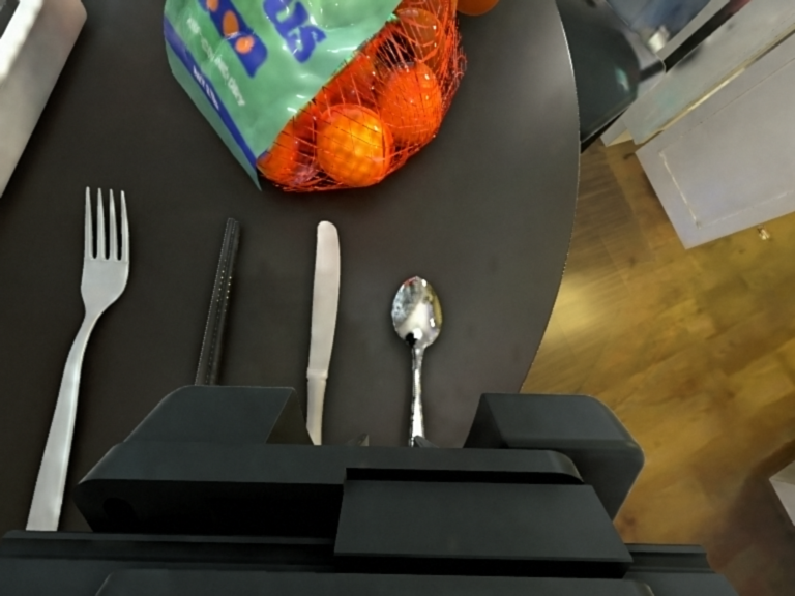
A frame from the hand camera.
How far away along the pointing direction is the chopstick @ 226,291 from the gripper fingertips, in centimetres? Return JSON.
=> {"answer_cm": 7.5}
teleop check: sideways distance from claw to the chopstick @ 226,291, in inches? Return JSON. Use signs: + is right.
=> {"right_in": -4.2}
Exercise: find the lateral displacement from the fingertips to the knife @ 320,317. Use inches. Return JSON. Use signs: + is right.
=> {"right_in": -1.9}
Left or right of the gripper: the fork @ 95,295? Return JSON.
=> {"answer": "left"}
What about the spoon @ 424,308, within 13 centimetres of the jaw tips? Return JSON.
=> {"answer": true}
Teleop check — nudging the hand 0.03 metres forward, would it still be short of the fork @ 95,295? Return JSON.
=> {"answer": true}
